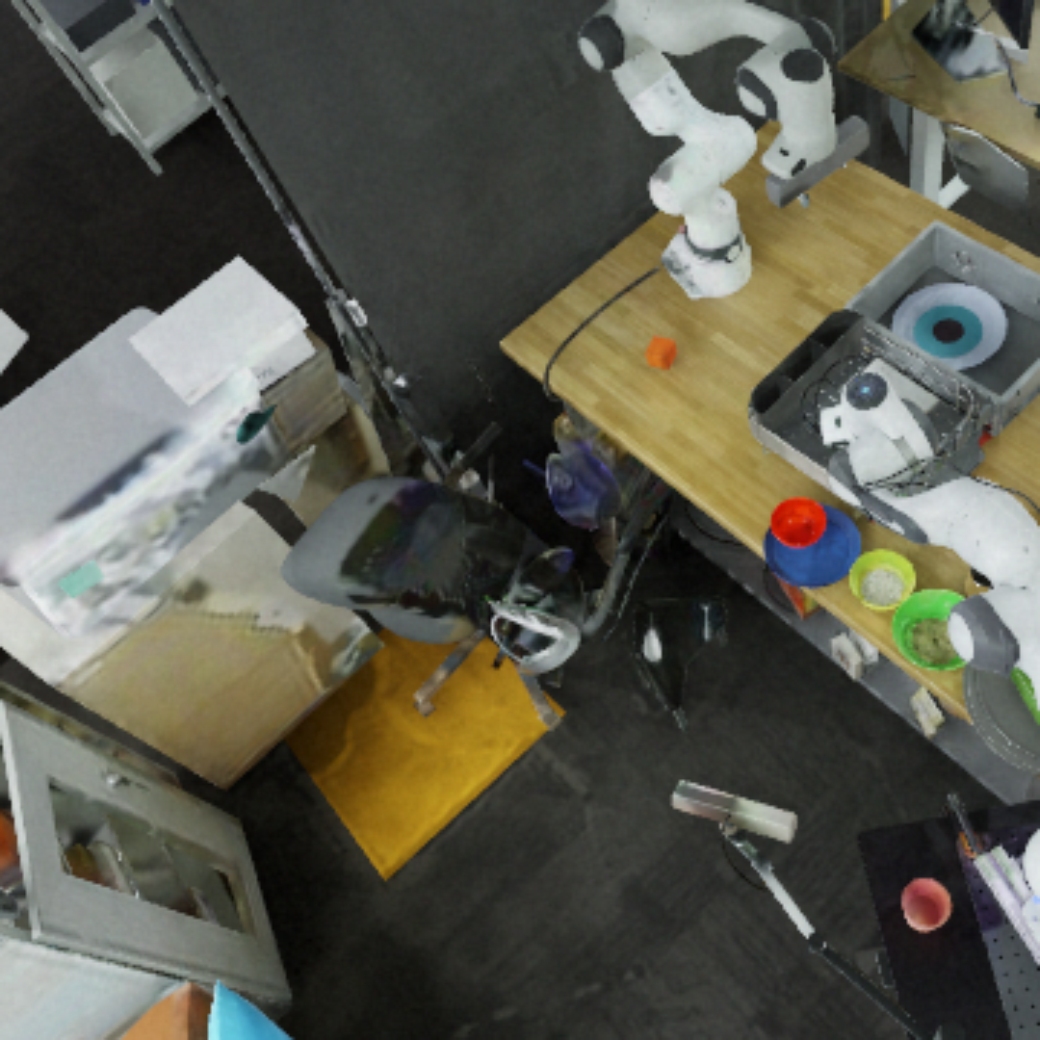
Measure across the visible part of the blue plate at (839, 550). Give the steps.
True size ≈ 18.6 cm
Opposite edges: (771, 569), (857, 528)
Size in pixels = √((857 − 771)² + (569 − 528)²) = 95 px
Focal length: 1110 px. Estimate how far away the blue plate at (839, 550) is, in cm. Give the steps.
Distance from the camera = focal length × true size ÷ size in pixels = 1110 × 18.6 ÷ 95 = 217.3 cm
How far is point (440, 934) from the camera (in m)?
2.78
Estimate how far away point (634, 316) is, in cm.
260.0
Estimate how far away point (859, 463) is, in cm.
179.8
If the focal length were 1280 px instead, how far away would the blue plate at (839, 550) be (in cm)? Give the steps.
Distance from the camera = focal length × true size ÷ size in pixels = 1280 × 18.6 ÷ 95 = 250.6 cm
